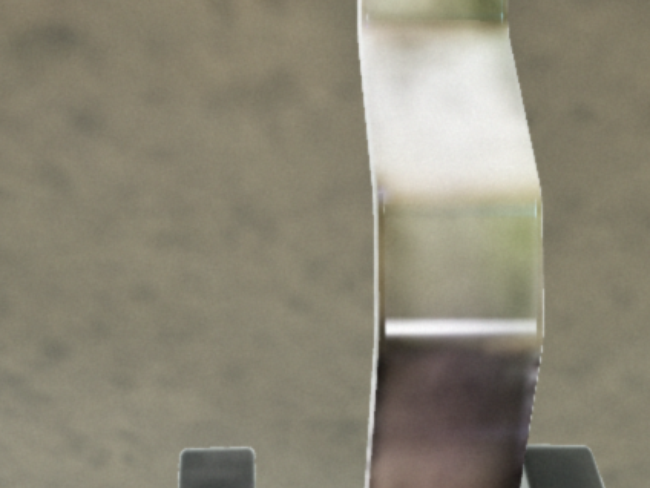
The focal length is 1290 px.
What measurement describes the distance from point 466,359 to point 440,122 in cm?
1.9

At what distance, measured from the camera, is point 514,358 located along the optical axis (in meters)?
0.098

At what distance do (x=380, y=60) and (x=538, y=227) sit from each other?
0.065ft

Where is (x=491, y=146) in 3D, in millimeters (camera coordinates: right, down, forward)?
(13, -8, 100)

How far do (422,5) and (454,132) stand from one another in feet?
0.045

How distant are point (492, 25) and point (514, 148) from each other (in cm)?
1.4

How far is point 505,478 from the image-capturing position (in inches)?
4.12

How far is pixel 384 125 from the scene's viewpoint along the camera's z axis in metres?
0.101

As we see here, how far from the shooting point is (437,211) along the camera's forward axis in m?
0.097

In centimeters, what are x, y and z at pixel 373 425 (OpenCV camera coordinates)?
(0.4, 1.4, 10.1)

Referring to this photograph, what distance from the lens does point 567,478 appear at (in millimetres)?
120

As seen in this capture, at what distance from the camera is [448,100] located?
4.07 inches

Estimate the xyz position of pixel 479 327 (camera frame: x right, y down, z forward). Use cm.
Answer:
(1.1, 0.6, 9.7)

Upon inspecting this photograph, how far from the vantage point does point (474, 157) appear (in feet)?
0.326

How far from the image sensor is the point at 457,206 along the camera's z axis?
9.7 cm

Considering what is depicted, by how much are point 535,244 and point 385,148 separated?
0.044ft

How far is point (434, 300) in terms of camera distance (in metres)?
0.097
